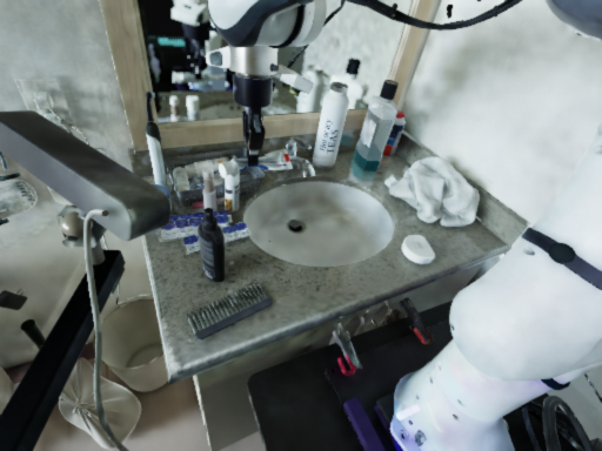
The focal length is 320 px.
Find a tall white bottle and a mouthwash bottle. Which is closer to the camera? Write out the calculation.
Tall white bottle: at (334, 112), depth ≈ 88.1 cm
Mouthwash bottle: at (373, 139), depth ≈ 97.0 cm
Comparison: 88.1 < 97.0
Closer: tall white bottle
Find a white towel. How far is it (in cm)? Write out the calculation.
Position in the image: (445, 195)
Endpoints: (409, 169), (472, 222)
Size in pixels = √((472 - 409)² + (222 - 169)²) = 82 px
Physical size ≈ 22.9 cm
Depth = focal length · physical size / size in pixels = 320 · 22.9 / 82 = 89.4 cm
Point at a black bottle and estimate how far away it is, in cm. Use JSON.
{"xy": [214, 261], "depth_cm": 59.6}
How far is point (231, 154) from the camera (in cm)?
91.3
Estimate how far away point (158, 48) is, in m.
0.689
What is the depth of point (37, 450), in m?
1.043
